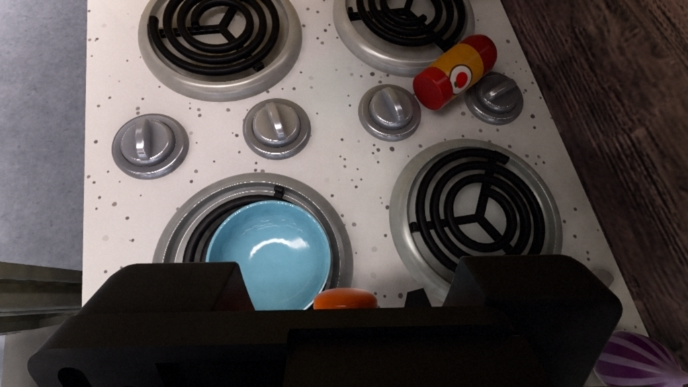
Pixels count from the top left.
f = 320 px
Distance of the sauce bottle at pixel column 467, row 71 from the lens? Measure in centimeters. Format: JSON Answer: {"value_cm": 26.1}
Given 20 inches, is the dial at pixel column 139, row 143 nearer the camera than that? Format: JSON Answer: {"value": true}
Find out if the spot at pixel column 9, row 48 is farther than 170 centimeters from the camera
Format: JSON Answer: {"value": false}
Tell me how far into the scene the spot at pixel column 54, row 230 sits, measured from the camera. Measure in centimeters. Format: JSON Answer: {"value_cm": 75.0}
